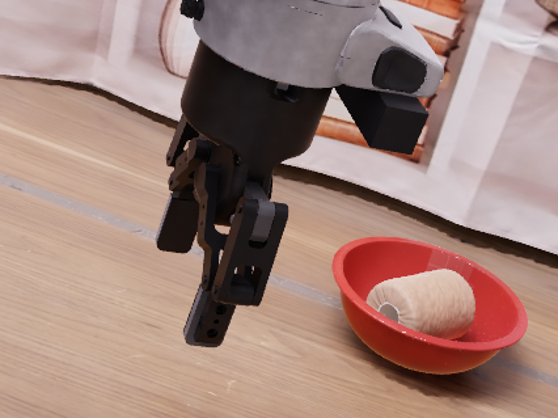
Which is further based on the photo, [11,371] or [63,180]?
[63,180]

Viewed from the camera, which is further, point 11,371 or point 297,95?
point 11,371

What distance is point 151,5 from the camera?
4.186 feet

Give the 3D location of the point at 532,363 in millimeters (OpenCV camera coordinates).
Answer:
(216, 132, 1089)

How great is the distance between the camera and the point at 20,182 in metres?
1.130

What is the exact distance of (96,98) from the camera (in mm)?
1335

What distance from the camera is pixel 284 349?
1.005 metres

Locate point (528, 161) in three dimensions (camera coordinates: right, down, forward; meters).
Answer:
(0.240, -0.045, 1.228)

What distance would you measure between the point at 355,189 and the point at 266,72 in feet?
2.235

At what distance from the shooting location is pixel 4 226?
105.7cm

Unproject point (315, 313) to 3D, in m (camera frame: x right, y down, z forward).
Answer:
(0.030, 0.087, 1.066)

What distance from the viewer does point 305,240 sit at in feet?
3.868

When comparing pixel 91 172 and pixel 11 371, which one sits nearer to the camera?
pixel 11 371

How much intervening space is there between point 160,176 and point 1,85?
211mm

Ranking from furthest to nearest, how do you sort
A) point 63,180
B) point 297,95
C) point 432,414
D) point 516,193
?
point 516,193, point 63,180, point 432,414, point 297,95

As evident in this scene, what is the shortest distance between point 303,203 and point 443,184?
0.138m

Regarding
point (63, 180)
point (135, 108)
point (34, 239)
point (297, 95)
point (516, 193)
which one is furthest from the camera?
point (135, 108)

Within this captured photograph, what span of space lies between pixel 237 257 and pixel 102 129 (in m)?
0.647

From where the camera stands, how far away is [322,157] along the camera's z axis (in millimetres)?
1271

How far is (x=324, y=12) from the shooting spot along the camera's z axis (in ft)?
2.039

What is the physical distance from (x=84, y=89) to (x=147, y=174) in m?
0.184

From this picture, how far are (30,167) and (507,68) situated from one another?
1.471 ft

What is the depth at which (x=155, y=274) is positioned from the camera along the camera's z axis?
1.053 m
